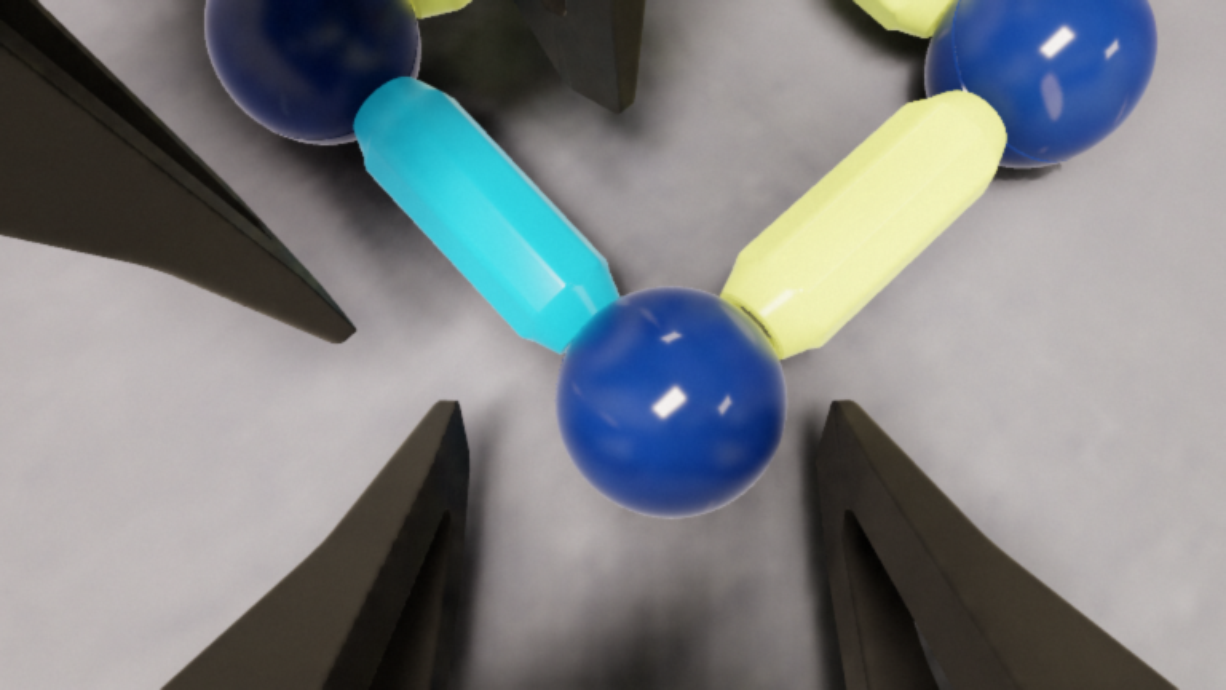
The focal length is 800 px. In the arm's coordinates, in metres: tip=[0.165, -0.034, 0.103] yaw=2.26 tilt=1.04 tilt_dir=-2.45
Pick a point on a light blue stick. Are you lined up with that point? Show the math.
Light blue stick: pixel (554, 294)
Where the gripper would land if lowered vertically: (640, 445)
Offset right in the picture: about -0.013 m
Offset up in the picture: about 0.021 m
Picture right, in the arm's axes = (cos(yaw), sin(yaw)) = (cos(2.26), sin(2.26)) = (-0.636, 0.772)
Picture up, in the arm's axes = (-sin(yaw), cos(yaw)) = (-0.772, -0.636)
Move = offset right * picture right + offset up * picture up = -0.013 * (-0.636, 0.772) + 0.021 * (-0.772, -0.636) = (-0.008, -0.023) m
New position = tip + move = (0.165, -0.034) + (-0.008, -0.023) = (0.157, -0.057) m
Length of the move = sqrt((-0.008)^2 + (-0.023)^2) = 0.024 m
Lined up (within 0.02 m)? 0.024 >= 0.02, so no
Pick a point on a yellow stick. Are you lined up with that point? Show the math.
Yellow stick: pixel (797, 299)
Where the gripper would land if lowered vertically: (640, 445)
Offset right in the picture: about 0.022 m
Offset up in the picture: about 0.018 m
Picture right, in the arm's axes = (cos(yaw), sin(yaw)) = (cos(2.26), sin(2.26)) = (-0.636, 0.772)
Picture up, in the arm's axes = (-sin(yaw), cos(yaw)) = (-0.772, -0.636)
Move = offset right * picture right + offset up * picture up = 0.022 * (-0.636, 0.772) + 0.018 * (-0.772, -0.636) = (-0.028, 0.006) m
New position = tip + move = (0.165, -0.034) + (-0.028, 0.006) = (0.137, -0.028) m
Length of the move = sqrt((-0.028)^2 + 0.006^2) = 0.029 m
Lined up (within 0.02 m)? 0.029 >= 0.02, so no
